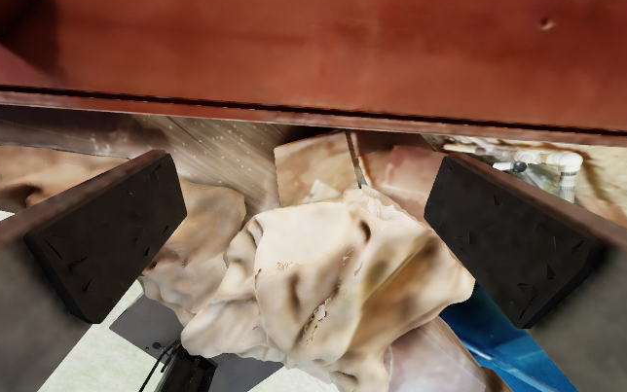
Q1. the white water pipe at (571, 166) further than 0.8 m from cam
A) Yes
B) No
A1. B)

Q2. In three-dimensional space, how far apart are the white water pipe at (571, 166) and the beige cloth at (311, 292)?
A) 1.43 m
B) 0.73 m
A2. B)

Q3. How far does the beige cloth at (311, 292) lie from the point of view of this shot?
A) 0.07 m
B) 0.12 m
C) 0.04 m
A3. B)

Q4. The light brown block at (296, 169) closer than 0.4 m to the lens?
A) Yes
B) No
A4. A)

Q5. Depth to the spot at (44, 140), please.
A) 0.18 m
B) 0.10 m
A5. A)

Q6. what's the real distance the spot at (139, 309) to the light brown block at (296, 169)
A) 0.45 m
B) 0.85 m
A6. B)

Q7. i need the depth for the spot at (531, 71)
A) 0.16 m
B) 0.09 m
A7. A)

